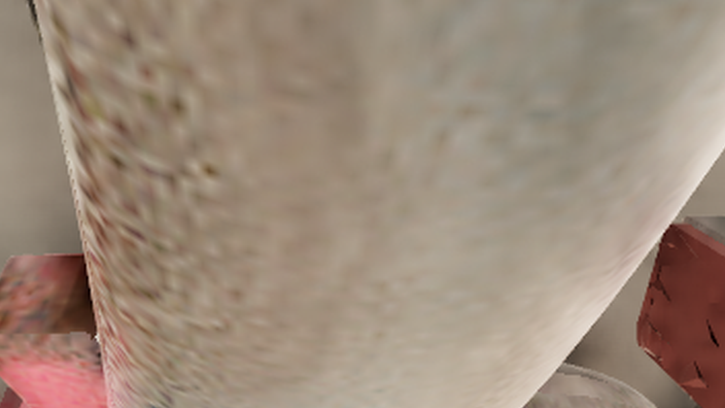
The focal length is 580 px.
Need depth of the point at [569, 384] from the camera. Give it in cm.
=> 11.1 cm.
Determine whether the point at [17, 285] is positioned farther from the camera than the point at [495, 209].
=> Yes.
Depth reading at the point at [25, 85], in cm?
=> 7.8 cm.
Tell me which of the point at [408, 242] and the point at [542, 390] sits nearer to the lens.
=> The point at [408, 242].
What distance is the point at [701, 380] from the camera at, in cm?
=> 6.5 cm.
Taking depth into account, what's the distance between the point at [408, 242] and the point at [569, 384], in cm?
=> 9.1 cm.
